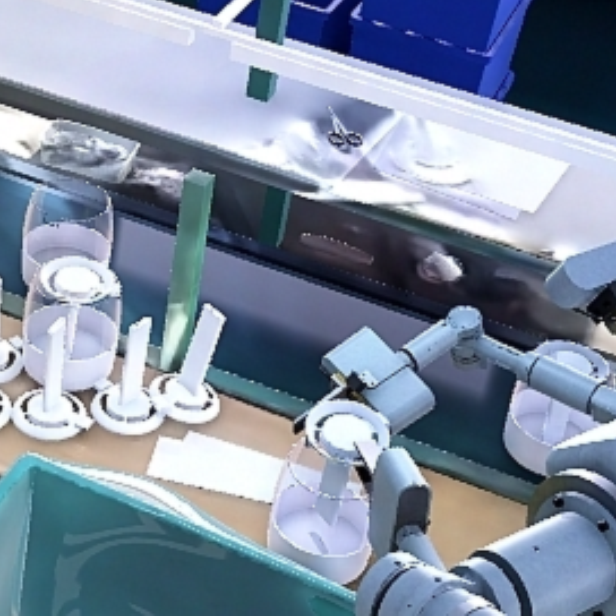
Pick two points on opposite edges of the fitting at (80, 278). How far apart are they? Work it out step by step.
True span ≈ 11.3 cm
Opposite edges: (43, 286), (110, 273)
Apparent span = sqrt((110 - 43)^2 + (286 - 273)^2) = 68 px
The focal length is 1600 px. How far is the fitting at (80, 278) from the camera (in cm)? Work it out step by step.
Depth = focal length * true span / apparent span = 1600 * 11.3 / 68 = 265.9 cm
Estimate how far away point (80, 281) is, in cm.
254.4
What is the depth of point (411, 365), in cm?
232.4
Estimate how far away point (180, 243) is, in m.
2.508
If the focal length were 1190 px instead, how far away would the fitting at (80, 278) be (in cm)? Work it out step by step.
Depth = focal length * true span / apparent span = 1190 * 11.3 / 68 = 197.8 cm
